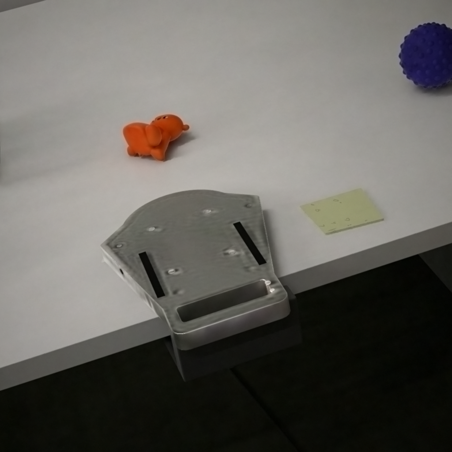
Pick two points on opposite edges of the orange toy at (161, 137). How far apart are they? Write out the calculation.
True span ~ 7.7 cm
Edges: (127, 147), (181, 132)
Apparent span = sqrt((181 - 127)**2 + (147 - 132)**2) = 56 px
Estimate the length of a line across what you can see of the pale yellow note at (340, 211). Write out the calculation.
True span ~ 7.2 cm
Edges: (312, 220), (372, 203)
Apparent span = sqrt((372 - 312)**2 + (220 - 203)**2) = 62 px
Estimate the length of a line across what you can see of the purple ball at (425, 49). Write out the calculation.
True span ~ 8.7 cm
Edges: (425, 23), (425, 88)
Apparent span = 88 - 23 = 65 px
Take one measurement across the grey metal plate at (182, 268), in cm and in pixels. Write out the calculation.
True span ~ 14.2 cm
Edges: (143, 301), (270, 255)
Apparent span = sqrt((270 - 143)**2 + (301 - 255)**2) = 135 px
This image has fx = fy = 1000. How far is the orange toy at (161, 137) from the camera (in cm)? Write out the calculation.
Depth = focal length * true span / apparent span = 1000 * 7.7 / 56 = 137.5 cm
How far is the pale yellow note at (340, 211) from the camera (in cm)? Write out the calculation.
Depth = focal length * true span / apparent span = 1000 * 7.2 / 62 = 116.1 cm
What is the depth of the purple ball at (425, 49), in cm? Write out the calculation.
Depth = focal length * true span / apparent span = 1000 * 8.7 / 65 = 133.8 cm
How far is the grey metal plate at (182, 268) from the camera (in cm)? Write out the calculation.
Depth = focal length * true span / apparent span = 1000 * 14.2 / 135 = 105.2 cm
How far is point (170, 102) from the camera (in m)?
1.495
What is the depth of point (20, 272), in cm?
115.9
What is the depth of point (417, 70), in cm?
133.4
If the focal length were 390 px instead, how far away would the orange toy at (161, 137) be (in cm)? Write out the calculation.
Depth = focal length * true span / apparent span = 390 * 7.7 / 56 = 53.6 cm
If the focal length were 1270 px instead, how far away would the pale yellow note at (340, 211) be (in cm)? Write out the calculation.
Depth = focal length * true span / apparent span = 1270 * 7.2 / 62 = 147.5 cm
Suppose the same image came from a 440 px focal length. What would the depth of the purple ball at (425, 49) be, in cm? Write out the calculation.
Depth = focal length * true span / apparent span = 440 * 8.7 / 65 = 58.9 cm
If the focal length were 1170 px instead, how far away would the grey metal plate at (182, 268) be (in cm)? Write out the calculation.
Depth = focal length * true span / apparent span = 1170 * 14.2 / 135 = 123.1 cm
